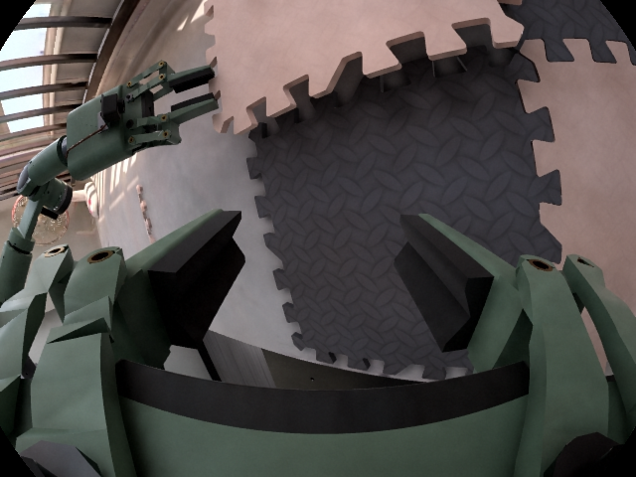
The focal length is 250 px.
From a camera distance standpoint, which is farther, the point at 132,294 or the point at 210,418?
the point at 132,294

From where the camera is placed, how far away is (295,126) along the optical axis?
0.235 m

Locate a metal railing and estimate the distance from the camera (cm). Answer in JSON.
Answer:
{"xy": [94, 76], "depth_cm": 36.4}

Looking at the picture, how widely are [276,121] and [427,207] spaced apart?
0.172 metres

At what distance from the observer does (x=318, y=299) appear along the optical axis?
277 millimetres

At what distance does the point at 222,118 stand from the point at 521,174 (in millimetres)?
276

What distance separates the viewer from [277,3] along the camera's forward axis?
162 mm

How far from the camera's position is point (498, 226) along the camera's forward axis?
0.160 meters

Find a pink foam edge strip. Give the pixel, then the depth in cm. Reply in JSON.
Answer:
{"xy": [147, 226], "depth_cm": 52.8}

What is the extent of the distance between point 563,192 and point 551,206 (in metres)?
0.016

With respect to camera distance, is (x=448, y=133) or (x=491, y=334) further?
(x=448, y=133)

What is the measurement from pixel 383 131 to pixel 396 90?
0.037 m

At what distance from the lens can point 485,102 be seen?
0.140 meters

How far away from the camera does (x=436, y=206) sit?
0.605 feet

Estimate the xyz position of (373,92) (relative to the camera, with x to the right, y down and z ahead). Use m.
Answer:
(0.046, -0.122, 0.185)

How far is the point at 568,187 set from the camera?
0.119m

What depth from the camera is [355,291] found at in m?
0.248

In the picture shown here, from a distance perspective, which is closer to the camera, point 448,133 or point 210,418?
point 210,418

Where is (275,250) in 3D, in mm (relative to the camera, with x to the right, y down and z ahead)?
(-49, 14, 294)
